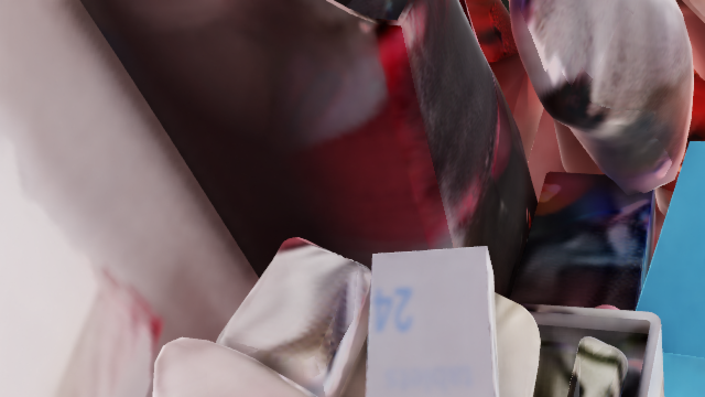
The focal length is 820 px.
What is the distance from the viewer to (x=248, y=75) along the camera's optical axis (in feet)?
1.101

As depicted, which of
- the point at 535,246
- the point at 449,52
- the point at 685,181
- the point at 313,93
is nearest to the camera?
the point at 313,93

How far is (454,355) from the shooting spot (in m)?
0.319

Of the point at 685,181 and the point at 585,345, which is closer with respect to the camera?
the point at 585,345

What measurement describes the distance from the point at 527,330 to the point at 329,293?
0.086m

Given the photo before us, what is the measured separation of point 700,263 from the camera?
0.405 meters

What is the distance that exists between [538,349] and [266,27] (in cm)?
17.6

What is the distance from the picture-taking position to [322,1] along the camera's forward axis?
0.297 meters

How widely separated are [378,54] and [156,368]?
156mm

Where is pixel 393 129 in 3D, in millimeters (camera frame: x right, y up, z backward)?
(18, 29, -347)

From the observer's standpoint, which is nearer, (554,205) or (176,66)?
(176,66)

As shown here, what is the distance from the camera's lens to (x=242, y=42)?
32.0 centimetres

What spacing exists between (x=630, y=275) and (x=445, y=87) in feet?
0.582

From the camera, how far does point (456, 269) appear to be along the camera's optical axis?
1.118ft

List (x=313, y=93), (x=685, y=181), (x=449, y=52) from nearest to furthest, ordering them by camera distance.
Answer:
1. (x=313, y=93)
2. (x=449, y=52)
3. (x=685, y=181)

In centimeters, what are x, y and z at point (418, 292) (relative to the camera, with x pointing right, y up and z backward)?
(2.7, -3.9, -33.9)

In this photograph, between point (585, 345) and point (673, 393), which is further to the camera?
point (673, 393)

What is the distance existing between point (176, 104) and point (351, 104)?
8.6 centimetres

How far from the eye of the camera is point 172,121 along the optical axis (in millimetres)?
386

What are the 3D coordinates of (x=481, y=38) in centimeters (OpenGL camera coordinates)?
(10.4, 12.9, -65.8)

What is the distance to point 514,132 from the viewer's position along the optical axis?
0.474 meters

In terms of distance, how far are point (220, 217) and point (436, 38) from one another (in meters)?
0.174

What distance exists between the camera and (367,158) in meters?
0.359
